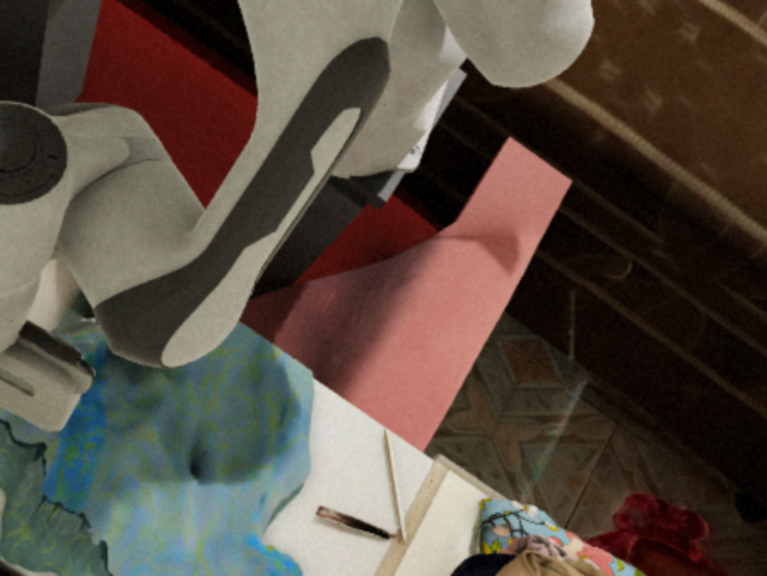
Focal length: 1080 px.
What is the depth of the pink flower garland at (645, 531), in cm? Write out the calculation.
Real size ≈ 21.2 cm
Edges: (611, 517), (702, 555)
Apparent size = √((702 - 611)² + (555 - 517)²) = 99 px
Distance from the camera = focal length · real size / apparent size = 1080 · 21.2 / 99 = 231.3 cm
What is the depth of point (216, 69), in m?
1.726
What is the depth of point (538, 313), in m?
1.998
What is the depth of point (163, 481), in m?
1.026
